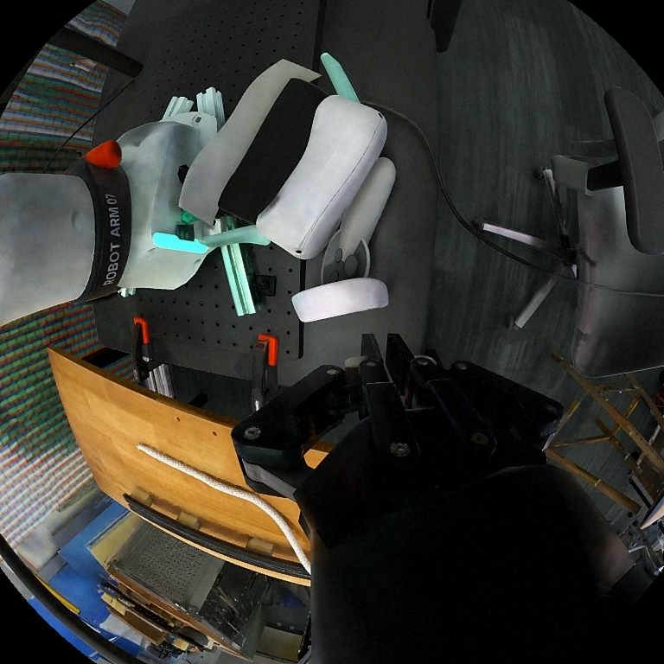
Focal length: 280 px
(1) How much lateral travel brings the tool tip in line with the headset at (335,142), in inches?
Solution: Left by 1.0 in.
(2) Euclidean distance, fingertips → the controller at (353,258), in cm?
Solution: 12.4 cm.
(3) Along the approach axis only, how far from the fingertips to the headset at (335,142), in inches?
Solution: 2.9 in.
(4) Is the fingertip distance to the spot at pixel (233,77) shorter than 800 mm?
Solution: Yes.
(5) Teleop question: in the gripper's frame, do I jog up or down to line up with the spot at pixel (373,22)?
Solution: Up.
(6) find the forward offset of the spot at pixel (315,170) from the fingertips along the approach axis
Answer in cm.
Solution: 7.6 cm.
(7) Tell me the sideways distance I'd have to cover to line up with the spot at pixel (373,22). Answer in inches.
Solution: Right by 1.2 in.
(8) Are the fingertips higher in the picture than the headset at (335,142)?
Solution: No.
